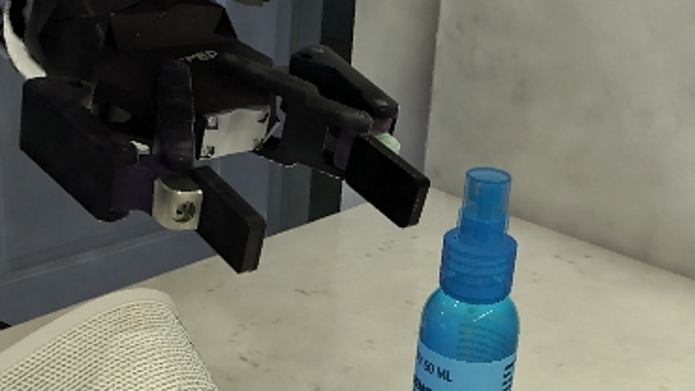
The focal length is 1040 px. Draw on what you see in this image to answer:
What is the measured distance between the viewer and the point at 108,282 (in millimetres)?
2148

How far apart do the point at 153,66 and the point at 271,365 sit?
0.436 feet

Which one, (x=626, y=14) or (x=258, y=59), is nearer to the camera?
(x=258, y=59)

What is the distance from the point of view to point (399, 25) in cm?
67.2

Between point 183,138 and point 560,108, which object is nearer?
point 183,138

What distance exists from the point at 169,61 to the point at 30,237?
5.503 feet

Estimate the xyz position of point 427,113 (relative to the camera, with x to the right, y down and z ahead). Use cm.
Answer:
(5.1, -5.3, 67.2)

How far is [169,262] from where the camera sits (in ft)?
7.38

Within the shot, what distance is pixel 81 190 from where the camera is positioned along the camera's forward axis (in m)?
0.36

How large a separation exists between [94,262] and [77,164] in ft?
5.92

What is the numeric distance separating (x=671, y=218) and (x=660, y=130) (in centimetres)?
4.8

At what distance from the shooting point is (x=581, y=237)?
59.5 centimetres

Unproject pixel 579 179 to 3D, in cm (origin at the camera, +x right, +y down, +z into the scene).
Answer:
(13.1, -0.9, 58.8)

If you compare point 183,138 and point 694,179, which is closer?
point 183,138

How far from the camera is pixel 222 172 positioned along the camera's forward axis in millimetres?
2277

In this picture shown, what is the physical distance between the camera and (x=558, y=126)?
58.9 cm

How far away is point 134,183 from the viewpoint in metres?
0.35
